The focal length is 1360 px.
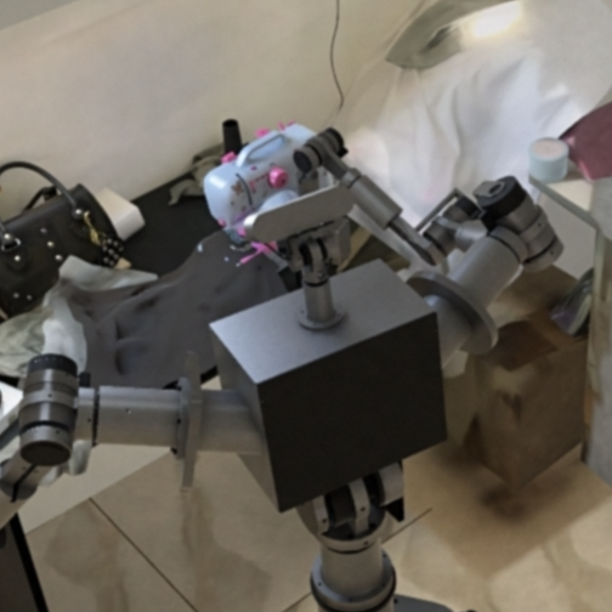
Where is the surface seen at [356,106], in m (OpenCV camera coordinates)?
(0.115, -0.456, 3.098)

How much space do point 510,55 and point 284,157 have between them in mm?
722

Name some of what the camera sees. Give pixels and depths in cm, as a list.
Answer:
- gray green cloth (10, 338): 261.2 cm
- black studded handbag (20, 250): 265.4 cm

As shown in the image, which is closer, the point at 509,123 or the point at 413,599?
the point at 413,599

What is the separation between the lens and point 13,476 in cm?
195.1

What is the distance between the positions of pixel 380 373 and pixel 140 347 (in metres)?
0.73

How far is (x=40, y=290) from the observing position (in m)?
2.68

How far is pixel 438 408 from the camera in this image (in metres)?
2.05

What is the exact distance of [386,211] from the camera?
8.131 feet

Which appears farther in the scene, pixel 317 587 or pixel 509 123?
pixel 509 123

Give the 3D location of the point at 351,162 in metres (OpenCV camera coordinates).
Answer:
(0.105, -0.330, 3.123)

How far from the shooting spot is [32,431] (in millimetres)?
1886

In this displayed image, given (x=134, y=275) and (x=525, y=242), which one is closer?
(x=525, y=242)

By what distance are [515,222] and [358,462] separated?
45.3 centimetres

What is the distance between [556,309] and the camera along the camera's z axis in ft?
10.66

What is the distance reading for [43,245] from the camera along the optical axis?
268.4 cm

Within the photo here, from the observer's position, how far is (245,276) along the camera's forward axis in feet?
8.73

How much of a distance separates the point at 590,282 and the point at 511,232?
3.634ft
